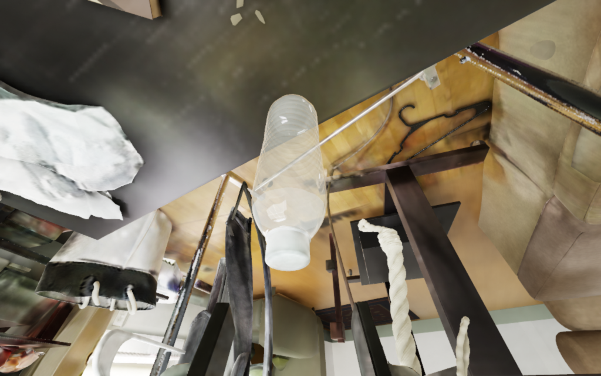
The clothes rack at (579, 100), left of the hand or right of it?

It's right for the clothes rack at (579, 100).

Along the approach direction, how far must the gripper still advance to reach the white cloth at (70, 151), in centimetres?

Still 19.7 centimetres.

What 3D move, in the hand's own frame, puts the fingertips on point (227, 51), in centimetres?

7.2 centimetres left, 13.8 centimetres up and 18.4 centimetres forward from the fingertips.

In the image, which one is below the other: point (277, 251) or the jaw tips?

The jaw tips appear below point (277, 251) in the image.

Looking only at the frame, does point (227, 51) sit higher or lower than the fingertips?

In the frame, point (227, 51) appears higher than the fingertips.

